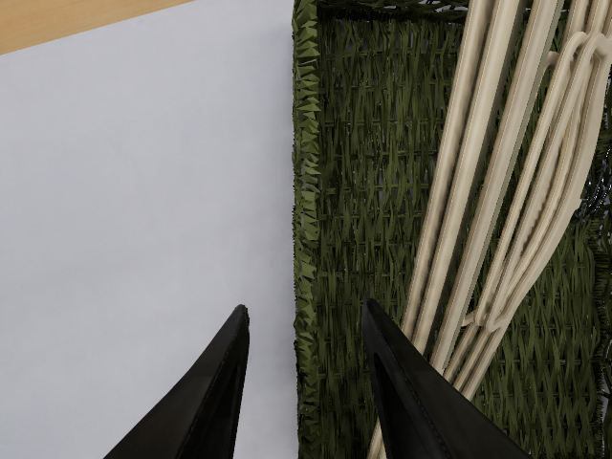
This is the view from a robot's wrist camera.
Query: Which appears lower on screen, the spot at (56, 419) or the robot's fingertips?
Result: The spot at (56, 419)
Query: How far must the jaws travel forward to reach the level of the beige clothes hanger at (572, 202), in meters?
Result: 0.06 m
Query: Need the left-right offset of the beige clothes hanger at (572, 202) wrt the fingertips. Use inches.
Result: 7 in right
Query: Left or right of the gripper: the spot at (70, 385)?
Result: Left
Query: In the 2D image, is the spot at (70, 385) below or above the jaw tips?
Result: Below
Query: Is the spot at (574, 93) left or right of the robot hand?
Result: Right
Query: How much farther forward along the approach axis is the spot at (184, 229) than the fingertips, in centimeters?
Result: 10 cm
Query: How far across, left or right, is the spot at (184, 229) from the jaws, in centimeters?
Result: 10 cm left
